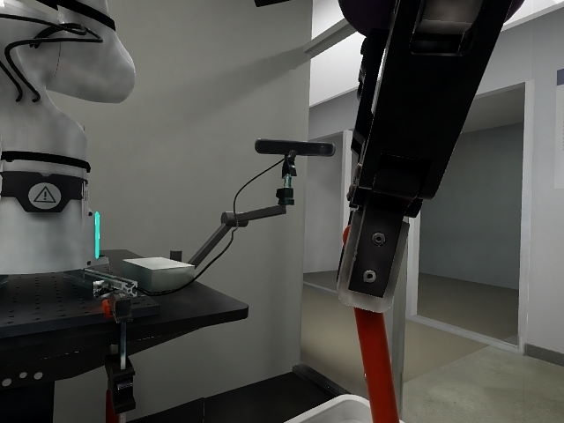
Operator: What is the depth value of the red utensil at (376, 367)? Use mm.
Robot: 131
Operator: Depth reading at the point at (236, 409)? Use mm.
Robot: 1692
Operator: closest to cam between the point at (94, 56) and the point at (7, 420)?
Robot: point at (7, 420)
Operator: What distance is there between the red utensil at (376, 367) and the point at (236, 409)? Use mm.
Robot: 1866
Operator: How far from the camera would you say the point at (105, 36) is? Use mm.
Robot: 500
